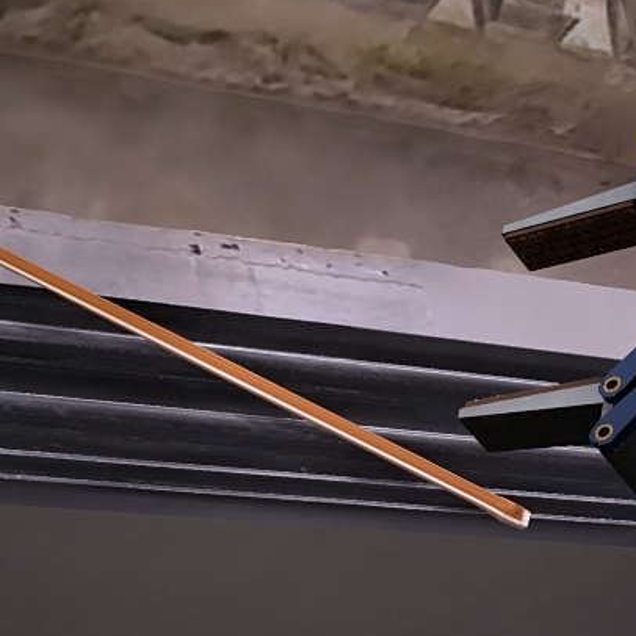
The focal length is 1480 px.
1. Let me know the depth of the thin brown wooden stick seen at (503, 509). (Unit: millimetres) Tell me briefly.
Depth: 619 mm.
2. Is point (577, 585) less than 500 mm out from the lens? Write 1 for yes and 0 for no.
0
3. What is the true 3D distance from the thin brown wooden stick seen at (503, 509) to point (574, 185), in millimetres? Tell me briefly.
~1665 mm
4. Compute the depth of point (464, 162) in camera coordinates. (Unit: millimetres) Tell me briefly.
Roughly 2164 mm from the viewpoint.
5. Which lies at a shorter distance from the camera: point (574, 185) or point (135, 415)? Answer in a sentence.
Point (135, 415) is nearer.
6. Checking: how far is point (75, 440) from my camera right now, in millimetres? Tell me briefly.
Roughly 578 mm from the viewpoint.
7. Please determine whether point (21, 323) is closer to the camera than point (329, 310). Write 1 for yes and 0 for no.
1
